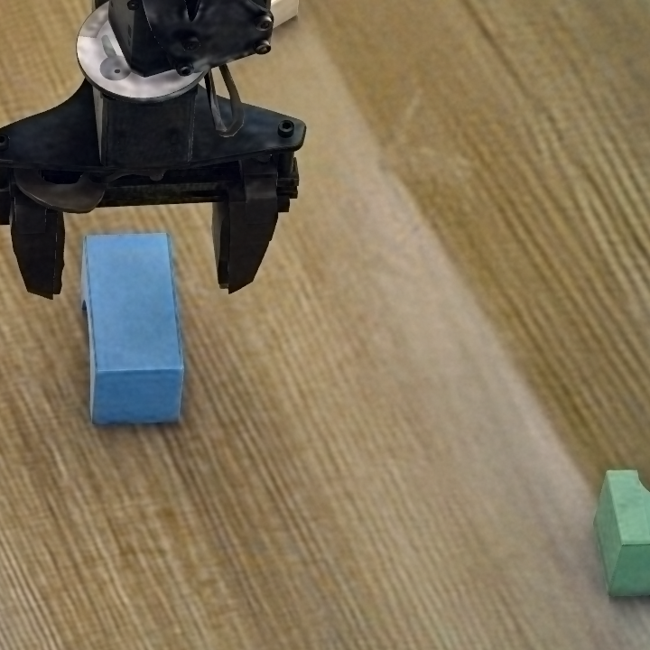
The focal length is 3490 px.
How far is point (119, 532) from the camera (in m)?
1.15
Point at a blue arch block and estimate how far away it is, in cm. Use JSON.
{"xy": [147, 324], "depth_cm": 116.9}
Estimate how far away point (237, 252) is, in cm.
113.4
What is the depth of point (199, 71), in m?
1.05
